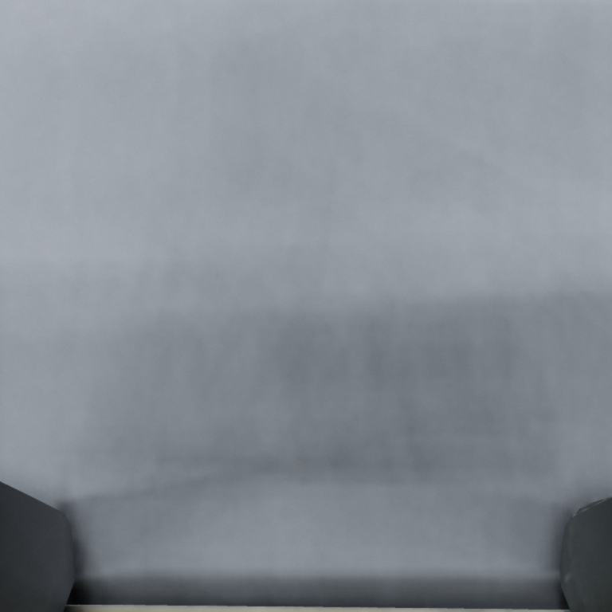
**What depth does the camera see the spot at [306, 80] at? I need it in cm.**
9.5 centimeters

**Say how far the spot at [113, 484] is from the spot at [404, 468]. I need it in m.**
0.041 meters

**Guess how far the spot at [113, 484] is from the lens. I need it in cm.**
9.3 centimeters

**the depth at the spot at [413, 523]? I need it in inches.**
3.6 inches

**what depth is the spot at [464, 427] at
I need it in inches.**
3.7 inches

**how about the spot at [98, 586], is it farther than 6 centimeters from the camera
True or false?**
true

